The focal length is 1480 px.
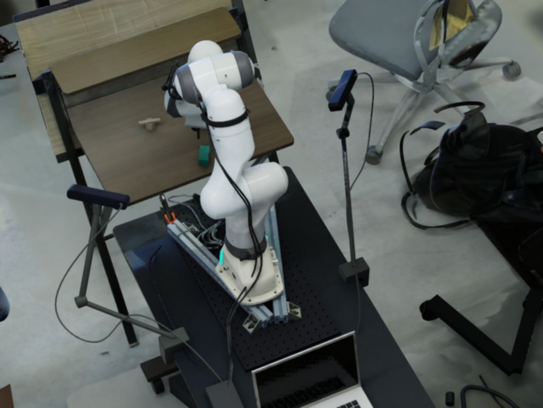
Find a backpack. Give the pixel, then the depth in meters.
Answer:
[453, 181], 5.391 meters

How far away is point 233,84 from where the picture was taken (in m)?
4.010

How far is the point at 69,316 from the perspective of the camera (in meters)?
5.204

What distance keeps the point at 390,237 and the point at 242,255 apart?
131.0cm

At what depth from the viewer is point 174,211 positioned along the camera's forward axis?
4582mm

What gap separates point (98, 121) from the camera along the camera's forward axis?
4.840 metres

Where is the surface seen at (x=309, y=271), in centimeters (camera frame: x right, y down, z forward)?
(11.4, 20.3, 443.4)

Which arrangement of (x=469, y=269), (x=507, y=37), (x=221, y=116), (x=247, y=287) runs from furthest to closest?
1. (x=507, y=37)
2. (x=469, y=269)
3. (x=247, y=287)
4. (x=221, y=116)

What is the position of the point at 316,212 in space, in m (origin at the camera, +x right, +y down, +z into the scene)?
(0.140, 0.027, 4.574)

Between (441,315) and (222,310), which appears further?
(441,315)

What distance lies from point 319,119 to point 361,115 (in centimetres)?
16.8

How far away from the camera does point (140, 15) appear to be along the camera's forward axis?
16.078ft

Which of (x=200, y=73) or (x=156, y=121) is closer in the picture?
(x=200, y=73)

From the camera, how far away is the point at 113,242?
540.7cm

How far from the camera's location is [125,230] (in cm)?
453.7

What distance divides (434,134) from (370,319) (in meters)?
1.568

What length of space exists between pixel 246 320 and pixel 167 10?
1.202 metres

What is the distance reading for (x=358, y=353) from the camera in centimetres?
425.2
